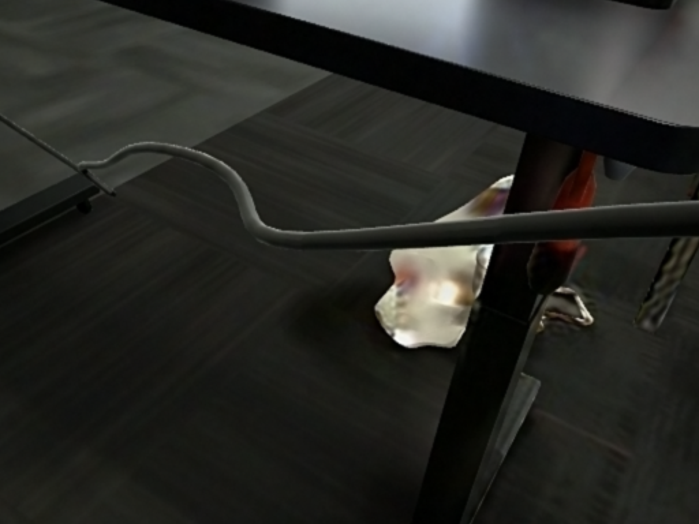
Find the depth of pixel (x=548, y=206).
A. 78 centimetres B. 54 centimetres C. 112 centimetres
B
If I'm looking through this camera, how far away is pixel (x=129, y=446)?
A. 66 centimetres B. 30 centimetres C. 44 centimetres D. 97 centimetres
D
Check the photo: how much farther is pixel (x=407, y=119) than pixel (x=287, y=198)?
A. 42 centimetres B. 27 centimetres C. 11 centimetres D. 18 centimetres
A
